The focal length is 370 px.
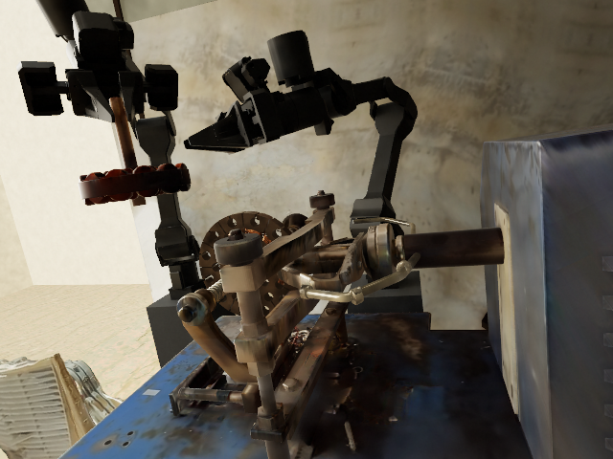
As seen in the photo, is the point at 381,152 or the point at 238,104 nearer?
the point at 238,104

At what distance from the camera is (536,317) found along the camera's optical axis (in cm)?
25.2

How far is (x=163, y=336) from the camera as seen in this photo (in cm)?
84.5

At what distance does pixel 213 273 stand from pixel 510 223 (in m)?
0.305

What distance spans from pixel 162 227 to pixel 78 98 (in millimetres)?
383

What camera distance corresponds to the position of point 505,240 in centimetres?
31.9

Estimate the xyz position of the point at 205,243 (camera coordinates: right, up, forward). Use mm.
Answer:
(-115, -16, 421)

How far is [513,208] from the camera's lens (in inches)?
11.29

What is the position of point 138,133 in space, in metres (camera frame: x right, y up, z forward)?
(-0.366, 0.209, 0.807)

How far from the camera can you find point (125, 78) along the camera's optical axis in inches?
19.16

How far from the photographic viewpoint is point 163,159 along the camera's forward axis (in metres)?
0.822

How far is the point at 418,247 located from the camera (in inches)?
13.80

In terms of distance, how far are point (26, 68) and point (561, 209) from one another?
1.810 feet

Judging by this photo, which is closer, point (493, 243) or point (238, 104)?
point (493, 243)

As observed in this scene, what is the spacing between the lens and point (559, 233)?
0.220 m

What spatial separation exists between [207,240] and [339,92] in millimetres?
315

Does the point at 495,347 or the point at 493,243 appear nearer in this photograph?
the point at 493,243
